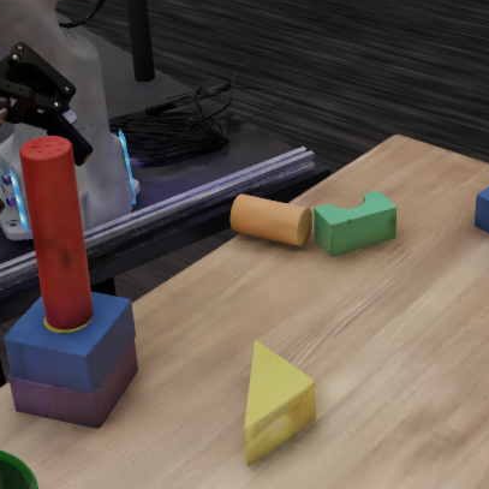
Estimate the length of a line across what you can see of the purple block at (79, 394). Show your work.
True size ≈ 9.5 cm
Endpoints: (16, 411), (132, 380)
Size in the image = √((132 - 16)² + (411 - 380)²) = 120 px
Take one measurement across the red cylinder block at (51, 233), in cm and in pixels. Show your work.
True size ≈ 3.7 cm
Endpoints: (32, 236), (82, 229)
Size in the image = √((82 - 32)² + (236 - 229)²) = 50 px
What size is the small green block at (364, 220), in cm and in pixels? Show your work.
True size ≈ 8.5 cm
Endpoints: (314, 234), (396, 212)
Size in the image = √((396 - 314)² + (234 - 212)²) = 85 px
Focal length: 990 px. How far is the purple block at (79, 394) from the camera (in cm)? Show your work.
Distance = focal length × true size / size in the image = 990 × 9.5 / 120 = 78.4 cm
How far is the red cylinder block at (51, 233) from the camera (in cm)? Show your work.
Distance = focal length × true size / size in the image = 990 × 3.7 / 50 = 73.3 cm
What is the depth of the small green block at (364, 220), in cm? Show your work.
Distance = focal length × true size / size in the image = 990 × 8.5 / 85 = 99.0 cm
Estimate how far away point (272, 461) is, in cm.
74.8
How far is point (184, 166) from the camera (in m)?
1.379
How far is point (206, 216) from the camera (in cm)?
126.1
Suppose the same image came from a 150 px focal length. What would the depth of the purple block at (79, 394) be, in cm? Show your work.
Distance = focal length × true size / size in the image = 150 × 9.5 / 120 = 11.9 cm
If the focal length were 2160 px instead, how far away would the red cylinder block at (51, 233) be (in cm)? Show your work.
Distance = focal length × true size / size in the image = 2160 × 3.7 / 50 = 159.8 cm
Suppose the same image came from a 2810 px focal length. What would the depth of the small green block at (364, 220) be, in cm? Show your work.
Distance = focal length × true size / size in the image = 2810 × 8.5 / 85 = 281.0 cm
